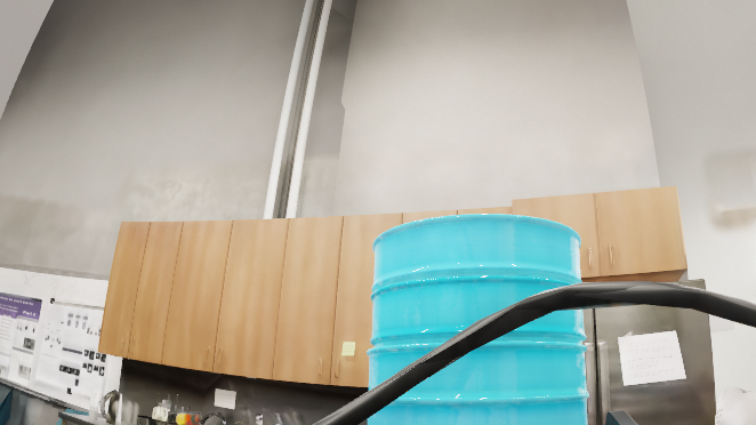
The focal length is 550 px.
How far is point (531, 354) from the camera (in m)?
0.144
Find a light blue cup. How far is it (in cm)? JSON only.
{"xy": [442, 251], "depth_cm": 15.7}
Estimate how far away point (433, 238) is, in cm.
16.0
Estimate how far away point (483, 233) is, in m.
0.157
